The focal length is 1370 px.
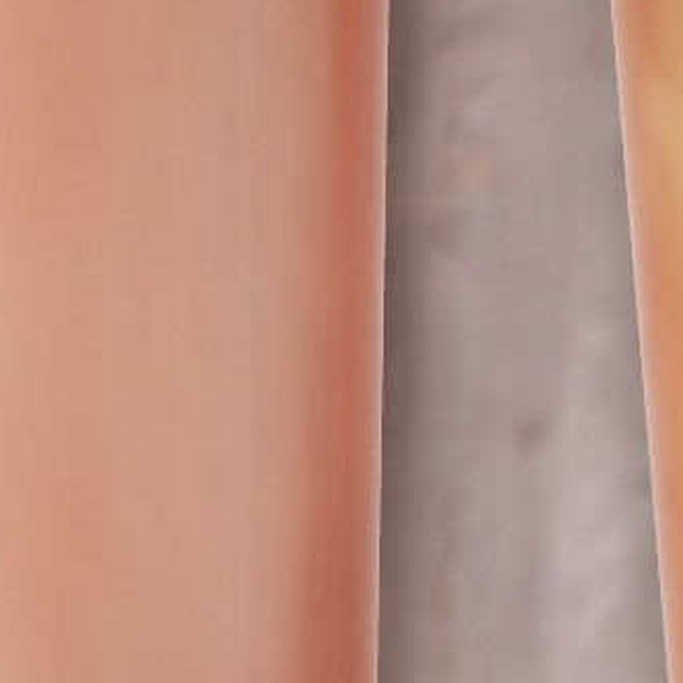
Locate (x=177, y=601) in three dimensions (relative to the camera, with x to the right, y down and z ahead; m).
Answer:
(-0.016, 0.025, 0.136)

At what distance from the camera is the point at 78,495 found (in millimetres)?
132

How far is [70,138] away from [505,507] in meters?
0.088

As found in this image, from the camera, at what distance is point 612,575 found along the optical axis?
0.187 meters

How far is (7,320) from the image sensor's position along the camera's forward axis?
0.130 m

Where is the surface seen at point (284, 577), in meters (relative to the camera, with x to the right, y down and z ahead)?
(-0.006, 0.023, 0.141)

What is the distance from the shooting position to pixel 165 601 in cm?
13.6

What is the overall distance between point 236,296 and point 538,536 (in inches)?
2.87

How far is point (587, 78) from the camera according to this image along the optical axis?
0.173 metres

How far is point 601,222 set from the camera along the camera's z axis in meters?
0.177

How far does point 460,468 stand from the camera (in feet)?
0.612

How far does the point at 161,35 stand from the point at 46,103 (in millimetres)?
12

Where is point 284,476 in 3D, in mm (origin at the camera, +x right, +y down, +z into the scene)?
(-6, 13, 139)

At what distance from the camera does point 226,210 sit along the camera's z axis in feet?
0.425

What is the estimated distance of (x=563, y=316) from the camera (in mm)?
180
